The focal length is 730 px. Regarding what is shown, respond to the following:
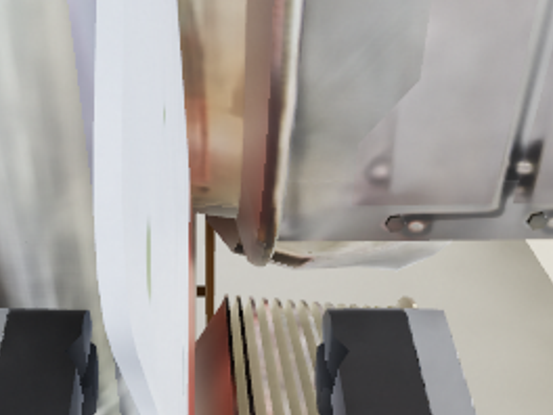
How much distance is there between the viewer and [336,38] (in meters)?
0.252

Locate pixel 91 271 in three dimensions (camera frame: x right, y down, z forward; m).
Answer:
(-0.028, 0.010, 0.108)

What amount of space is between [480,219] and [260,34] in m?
0.143

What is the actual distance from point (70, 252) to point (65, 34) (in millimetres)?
32

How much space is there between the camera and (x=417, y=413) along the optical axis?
8.2cm

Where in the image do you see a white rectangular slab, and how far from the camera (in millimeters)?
(128,260), 54 millimeters

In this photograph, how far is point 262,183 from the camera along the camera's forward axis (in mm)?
235

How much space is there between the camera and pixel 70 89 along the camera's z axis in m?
0.092

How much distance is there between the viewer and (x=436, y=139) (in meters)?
0.277

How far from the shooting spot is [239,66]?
0.720 ft

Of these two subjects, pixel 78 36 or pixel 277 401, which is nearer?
pixel 78 36

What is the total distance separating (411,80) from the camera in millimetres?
264

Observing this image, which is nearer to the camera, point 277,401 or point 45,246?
point 45,246

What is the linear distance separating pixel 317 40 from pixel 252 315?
13.3 centimetres

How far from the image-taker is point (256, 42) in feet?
0.660

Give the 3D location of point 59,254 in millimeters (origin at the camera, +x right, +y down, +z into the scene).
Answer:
(-31, 7, 103)

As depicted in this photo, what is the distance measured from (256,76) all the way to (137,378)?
0.502 ft
